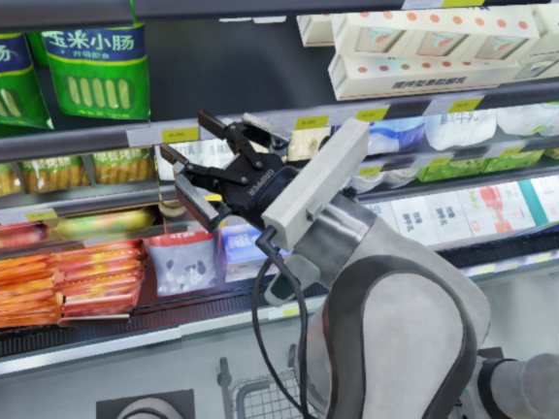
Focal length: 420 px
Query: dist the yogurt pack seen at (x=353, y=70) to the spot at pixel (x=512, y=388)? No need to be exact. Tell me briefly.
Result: About 66 cm, straight-line.
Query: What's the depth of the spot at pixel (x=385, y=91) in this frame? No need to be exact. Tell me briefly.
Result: Depth: 62 cm.
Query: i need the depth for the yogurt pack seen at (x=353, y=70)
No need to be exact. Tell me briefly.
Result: About 57 cm from the camera.
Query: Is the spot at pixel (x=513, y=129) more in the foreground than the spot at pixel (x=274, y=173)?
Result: No.
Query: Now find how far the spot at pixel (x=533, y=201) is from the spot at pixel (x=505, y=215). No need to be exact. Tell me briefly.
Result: About 11 cm apart.
